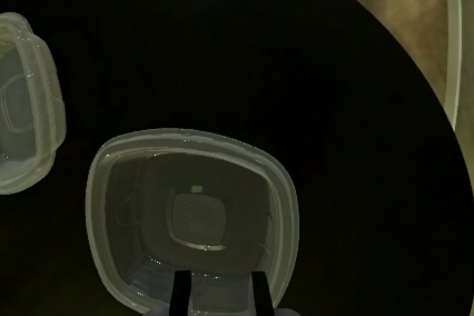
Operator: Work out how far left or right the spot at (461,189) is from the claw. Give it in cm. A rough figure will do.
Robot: 22 to the right
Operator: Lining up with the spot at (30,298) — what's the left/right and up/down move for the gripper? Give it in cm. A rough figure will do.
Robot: 28 to the left, 20 down
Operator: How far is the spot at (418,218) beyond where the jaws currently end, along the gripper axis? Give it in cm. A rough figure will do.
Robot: 9
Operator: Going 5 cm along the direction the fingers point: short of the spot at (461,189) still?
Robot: yes
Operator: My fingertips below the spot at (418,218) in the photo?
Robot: yes
